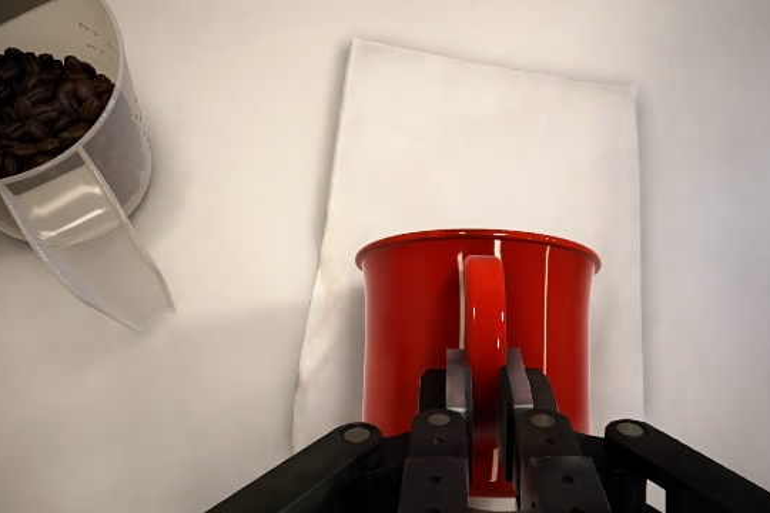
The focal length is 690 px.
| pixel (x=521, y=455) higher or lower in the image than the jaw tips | lower |
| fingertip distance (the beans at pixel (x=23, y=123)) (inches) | 7.5 |
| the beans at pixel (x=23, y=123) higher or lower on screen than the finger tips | higher |
